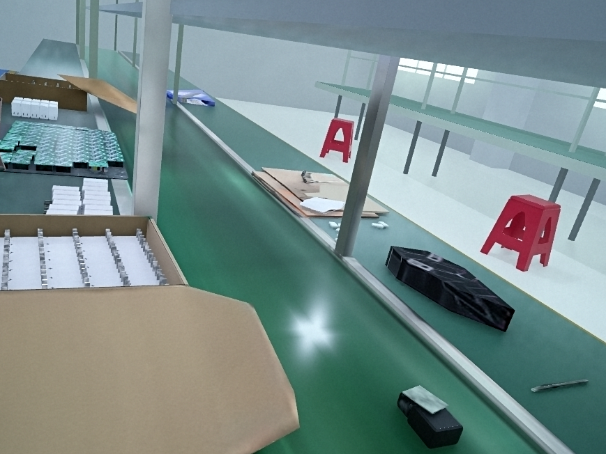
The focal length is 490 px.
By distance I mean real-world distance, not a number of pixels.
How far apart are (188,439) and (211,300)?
19.4 cm

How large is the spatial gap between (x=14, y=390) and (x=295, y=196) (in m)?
1.027

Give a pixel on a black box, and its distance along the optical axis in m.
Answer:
(474, 298), 0.882 m

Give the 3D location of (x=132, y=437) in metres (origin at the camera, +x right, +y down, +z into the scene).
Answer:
(-0.159, 0.198, 0.444)

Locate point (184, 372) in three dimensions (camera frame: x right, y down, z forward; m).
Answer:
(-0.128, 0.158, 0.519)

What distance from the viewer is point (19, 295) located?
529mm

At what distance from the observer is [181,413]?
0.479 metres

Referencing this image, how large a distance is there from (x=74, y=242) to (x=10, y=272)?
120mm

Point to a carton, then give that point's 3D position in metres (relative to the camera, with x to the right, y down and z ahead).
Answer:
(66, 92), at (-0.973, -0.550, 2.017)

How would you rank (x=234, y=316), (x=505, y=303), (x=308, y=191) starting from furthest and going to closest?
1. (x=308, y=191)
2. (x=505, y=303)
3. (x=234, y=316)

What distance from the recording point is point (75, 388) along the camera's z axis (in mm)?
465

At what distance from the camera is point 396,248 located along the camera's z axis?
3.403 feet

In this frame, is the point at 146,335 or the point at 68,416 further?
the point at 146,335

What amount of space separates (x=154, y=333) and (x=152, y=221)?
1.006 feet

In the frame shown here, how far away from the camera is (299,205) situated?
1336 mm

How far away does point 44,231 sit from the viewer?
759mm

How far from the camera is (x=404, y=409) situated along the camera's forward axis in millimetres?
614

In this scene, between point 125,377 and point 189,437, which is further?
point 125,377

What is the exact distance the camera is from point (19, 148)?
4.493 ft
